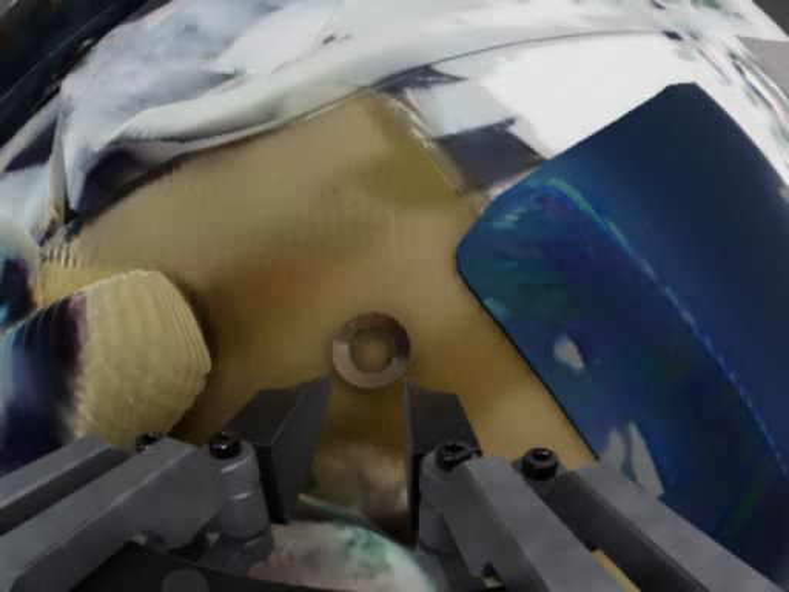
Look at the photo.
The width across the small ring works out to 32 mm.
